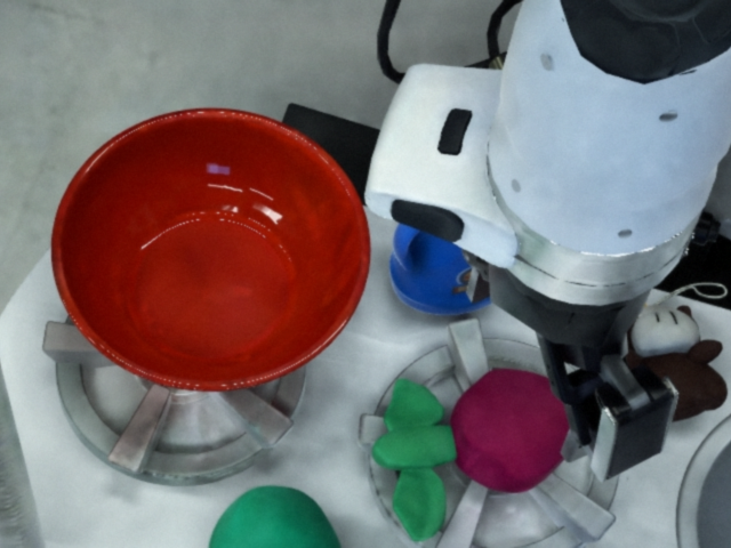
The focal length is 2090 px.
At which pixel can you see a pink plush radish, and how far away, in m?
(498, 451), 1.027 m

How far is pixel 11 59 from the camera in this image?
1.688 meters

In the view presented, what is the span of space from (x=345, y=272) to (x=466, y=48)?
0.689m

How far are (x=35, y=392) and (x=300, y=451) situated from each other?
14.2cm

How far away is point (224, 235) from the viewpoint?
43.50 inches

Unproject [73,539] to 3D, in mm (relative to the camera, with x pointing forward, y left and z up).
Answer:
(1052, 147, -134)

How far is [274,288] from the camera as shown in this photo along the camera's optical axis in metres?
1.093

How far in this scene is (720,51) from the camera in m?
0.680

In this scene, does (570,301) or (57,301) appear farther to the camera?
(57,301)

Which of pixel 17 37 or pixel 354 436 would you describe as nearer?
pixel 354 436

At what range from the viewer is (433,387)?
1099 mm

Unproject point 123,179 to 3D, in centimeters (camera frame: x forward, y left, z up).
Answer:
(108.3, 12.5, 4.9)

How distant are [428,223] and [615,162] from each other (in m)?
0.124

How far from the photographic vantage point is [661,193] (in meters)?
0.739

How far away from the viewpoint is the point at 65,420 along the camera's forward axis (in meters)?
1.081

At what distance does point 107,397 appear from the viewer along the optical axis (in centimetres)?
108.1

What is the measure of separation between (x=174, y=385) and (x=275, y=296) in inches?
4.04

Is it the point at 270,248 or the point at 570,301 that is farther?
the point at 270,248

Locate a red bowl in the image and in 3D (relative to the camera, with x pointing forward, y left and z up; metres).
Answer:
(144, 251), at (1.097, 0.116, 0.012)
